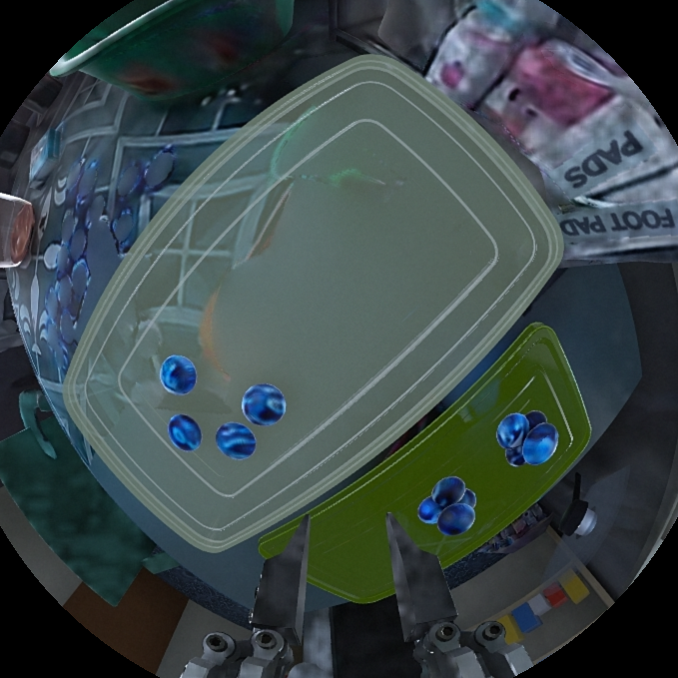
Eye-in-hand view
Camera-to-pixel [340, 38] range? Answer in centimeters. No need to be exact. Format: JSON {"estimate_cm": 12}
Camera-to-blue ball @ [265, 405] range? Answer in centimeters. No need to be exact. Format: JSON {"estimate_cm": 15}
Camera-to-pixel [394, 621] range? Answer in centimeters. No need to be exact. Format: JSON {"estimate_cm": 31}
